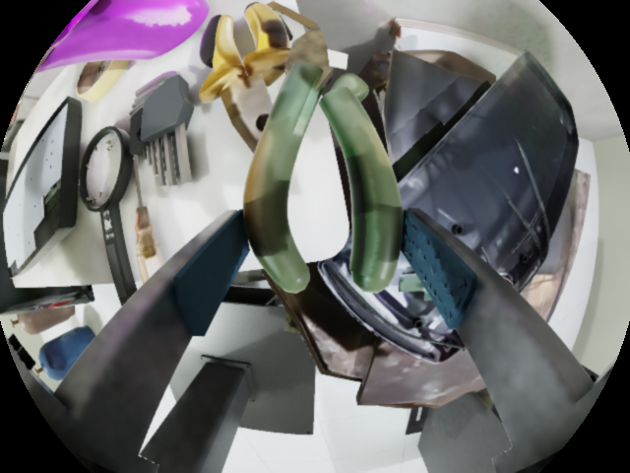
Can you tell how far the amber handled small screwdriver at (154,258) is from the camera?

About 140 millimeters.

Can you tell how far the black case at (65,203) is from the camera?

About 133 millimeters.

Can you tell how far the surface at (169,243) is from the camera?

About 156 millimeters.

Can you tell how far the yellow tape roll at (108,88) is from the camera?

About 137 millimeters.

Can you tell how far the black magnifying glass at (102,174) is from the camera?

About 143 millimeters.

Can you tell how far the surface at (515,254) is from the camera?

About 196 millimeters.

